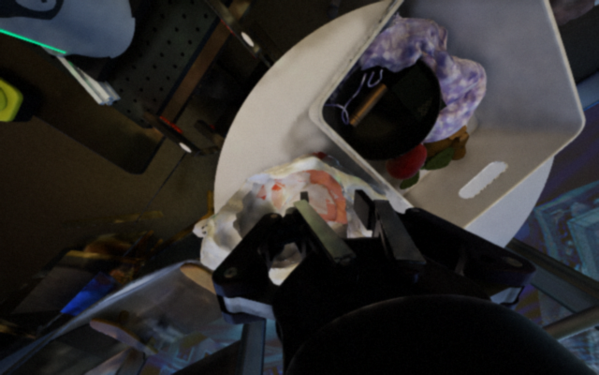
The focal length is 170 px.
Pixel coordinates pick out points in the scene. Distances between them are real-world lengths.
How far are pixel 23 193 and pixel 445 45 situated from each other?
2160 mm

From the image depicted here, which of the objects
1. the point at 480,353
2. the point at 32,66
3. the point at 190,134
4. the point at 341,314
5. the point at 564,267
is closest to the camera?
the point at 480,353

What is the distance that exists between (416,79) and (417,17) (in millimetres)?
169

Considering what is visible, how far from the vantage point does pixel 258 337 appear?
1.21 m

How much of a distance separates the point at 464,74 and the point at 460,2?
0.11 m

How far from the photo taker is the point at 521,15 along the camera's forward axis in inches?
9.50

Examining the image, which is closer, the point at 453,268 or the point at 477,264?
the point at 477,264

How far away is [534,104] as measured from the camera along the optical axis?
0.32 m

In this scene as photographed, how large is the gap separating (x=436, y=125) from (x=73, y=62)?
62.9cm

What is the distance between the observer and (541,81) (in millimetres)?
286

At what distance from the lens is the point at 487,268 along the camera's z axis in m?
0.07

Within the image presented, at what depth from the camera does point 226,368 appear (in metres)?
1.04

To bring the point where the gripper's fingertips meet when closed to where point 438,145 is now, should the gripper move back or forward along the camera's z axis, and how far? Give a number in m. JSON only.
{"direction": "forward", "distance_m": 0.222}

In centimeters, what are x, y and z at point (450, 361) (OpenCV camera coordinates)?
(2.4, 2.8, 2.8)

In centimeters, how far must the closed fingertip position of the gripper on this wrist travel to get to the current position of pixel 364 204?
3.7

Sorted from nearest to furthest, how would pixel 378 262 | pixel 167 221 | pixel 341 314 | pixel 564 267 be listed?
pixel 341 314 < pixel 378 262 < pixel 564 267 < pixel 167 221

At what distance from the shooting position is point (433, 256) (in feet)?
0.35

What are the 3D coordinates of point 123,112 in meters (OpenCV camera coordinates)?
(-0.343, -0.145, 0.340)

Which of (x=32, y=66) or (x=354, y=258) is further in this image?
(x=32, y=66)

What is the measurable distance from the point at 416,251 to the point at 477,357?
4.7 cm

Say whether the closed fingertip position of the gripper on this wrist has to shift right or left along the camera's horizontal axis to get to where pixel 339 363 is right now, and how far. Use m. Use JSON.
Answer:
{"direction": "left", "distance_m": 0.023}

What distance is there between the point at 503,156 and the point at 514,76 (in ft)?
0.49

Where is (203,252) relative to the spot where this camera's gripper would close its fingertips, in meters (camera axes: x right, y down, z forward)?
(-0.210, 0.111, 0.155)

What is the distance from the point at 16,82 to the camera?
30.6 centimetres

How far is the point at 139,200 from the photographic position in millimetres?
1188

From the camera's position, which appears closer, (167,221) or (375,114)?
(375,114)

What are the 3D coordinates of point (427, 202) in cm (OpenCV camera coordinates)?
(31.8, 3.8, 43.4)
